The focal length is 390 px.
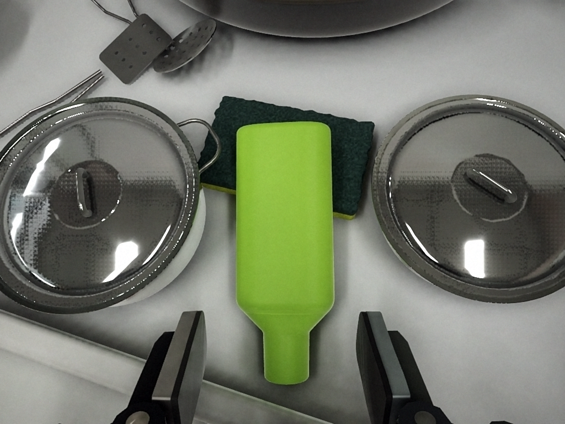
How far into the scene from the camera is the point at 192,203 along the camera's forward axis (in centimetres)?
16.7

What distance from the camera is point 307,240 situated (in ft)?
0.522

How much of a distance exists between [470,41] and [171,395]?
242 mm

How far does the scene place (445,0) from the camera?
0.208m

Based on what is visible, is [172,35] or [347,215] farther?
[172,35]

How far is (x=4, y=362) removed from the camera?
0.604 feet

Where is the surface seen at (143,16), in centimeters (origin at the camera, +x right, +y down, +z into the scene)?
(-8.6, -12.1, 24.1)

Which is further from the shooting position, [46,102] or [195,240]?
[46,102]

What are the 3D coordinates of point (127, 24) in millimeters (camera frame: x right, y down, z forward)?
(-101, -123, 253)

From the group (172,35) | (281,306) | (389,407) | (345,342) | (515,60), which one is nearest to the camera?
(389,407)

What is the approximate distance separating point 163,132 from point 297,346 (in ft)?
0.377

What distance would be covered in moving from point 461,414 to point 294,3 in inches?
7.80

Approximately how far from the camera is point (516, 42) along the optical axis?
22.7 centimetres

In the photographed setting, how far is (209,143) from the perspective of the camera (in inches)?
7.96

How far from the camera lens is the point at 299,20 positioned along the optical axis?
197mm

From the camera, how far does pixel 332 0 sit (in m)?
0.175

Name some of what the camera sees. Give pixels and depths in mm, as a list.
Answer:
- round silver cookware [458, 156]: 175 mm
- green bottle [283, 175]: 162 mm
- small slotted spoon [189, 39]: 240 mm
- small pan [404, 259]: 165 mm
- round lidded cookware [83, 166]: 174 mm
- small spatula [145, 40]: 238 mm

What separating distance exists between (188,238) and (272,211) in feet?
0.141
